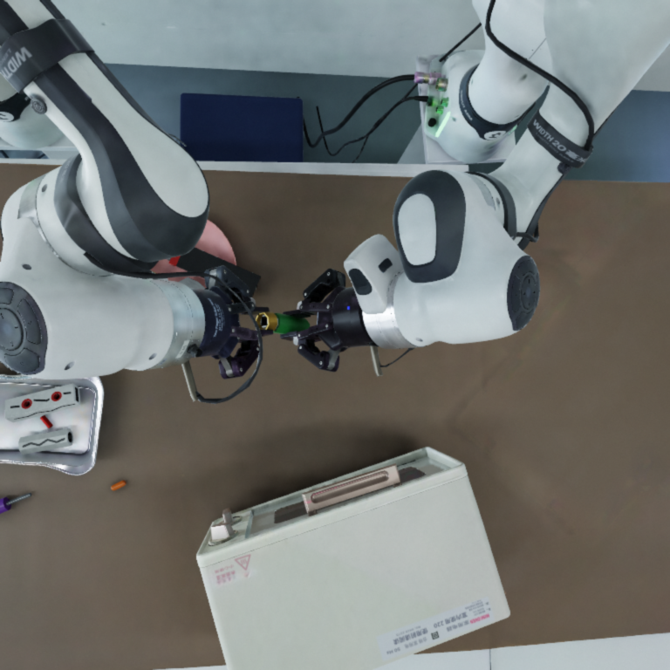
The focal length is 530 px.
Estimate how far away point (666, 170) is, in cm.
181.7
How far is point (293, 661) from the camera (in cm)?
65.5
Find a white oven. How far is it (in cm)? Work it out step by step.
Location: (314, 563)
Edges: (213, 615), (485, 531)
Span in pixels = √((485 - 213)² + (615 - 531)²) = 285 px
True span ≈ 35.8 cm
Distance = focal length × true span / span in pixels = 530 × 35.8 / 285 = 66.6 cm
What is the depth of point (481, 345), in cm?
91.5
